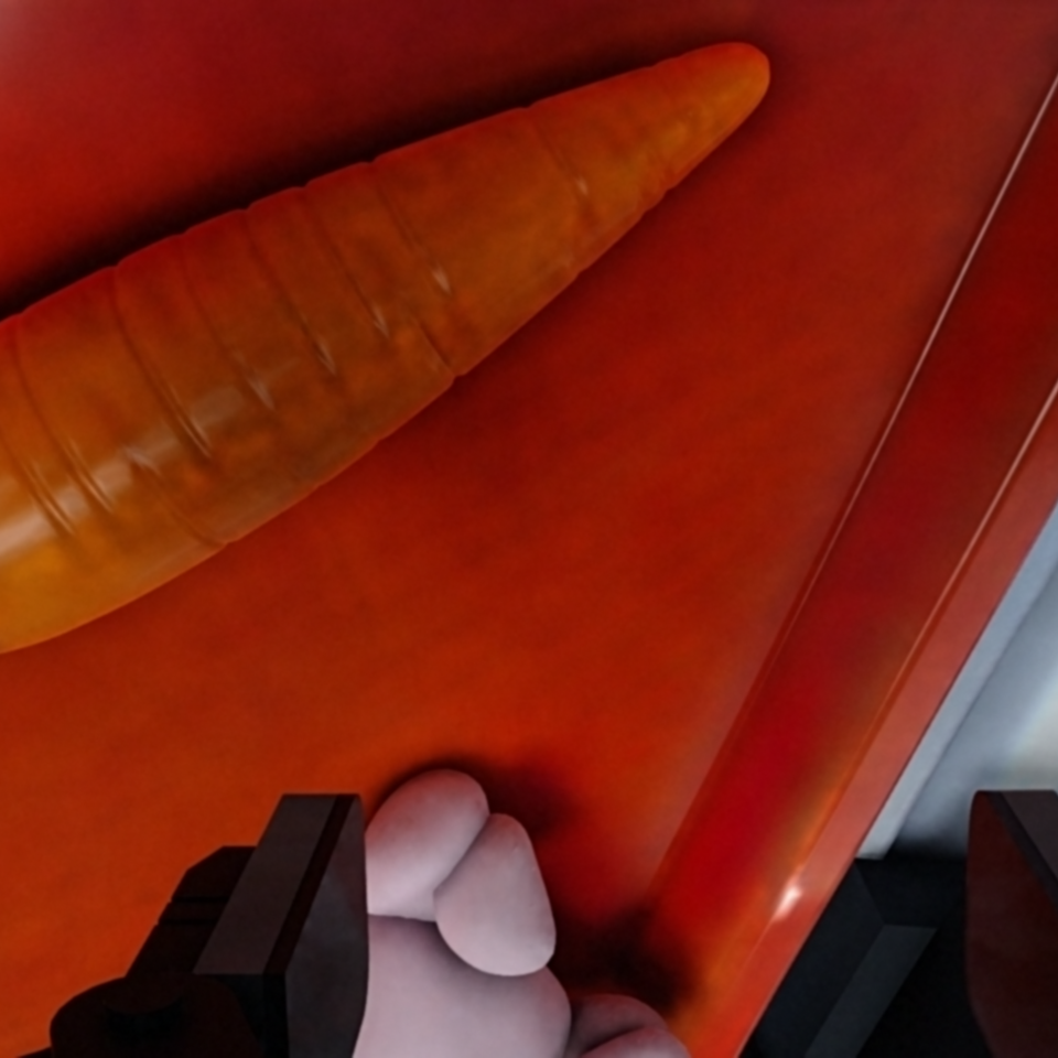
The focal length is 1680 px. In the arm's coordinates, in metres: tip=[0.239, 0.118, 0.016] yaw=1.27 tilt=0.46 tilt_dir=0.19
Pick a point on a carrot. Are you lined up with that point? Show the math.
Carrot: at (140, 416)
Going straight down, the gripper lands at: (531, 513)
Error right in the picture ≈ -0.041 m
Error up in the picture ≈ 0.037 m
Picture right, in the arm's axes = (cos(yaw), sin(yaw)) = (cos(1.27), sin(1.27)) = (0.296, 0.955)
Picture up, in the arm's axes = (-sin(yaw), cos(yaw)) = (-0.955, 0.296)
Move = error right × picture right + error up × picture up = -0.041 × (0.296, 0.955) + 0.037 × (-0.955, 0.296) = (-0.047, -0.028) m
New position = tip + move = (0.239, 0.118) + (-0.047, -0.028) = (0.192, 0.090) m
Distance to move = √((-0.047)² + (-0.028)²) = 0.055 m
Lined up (within 0.02 m)? 0.055 ≥ 0.02, so no
